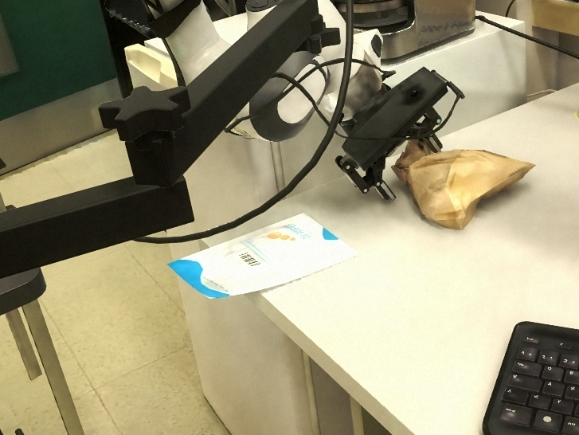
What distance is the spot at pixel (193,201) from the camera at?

The depth at the spot at pixel (193,201) is 135.2 cm.

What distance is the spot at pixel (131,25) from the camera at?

The depth at the spot at pixel (131,25) is 208.8 cm.

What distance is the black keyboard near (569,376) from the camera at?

The depth at the black keyboard near (569,376) is 70.1 cm.

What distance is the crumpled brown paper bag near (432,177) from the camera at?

The depth at the crumpled brown paper bag near (432,177) is 100.9 cm.

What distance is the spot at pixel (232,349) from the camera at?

The depth at the spot at pixel (232,349) is 145.7 cm.

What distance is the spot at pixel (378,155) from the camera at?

The depth at the spot at pixel (378,155) is 90.9 cm.

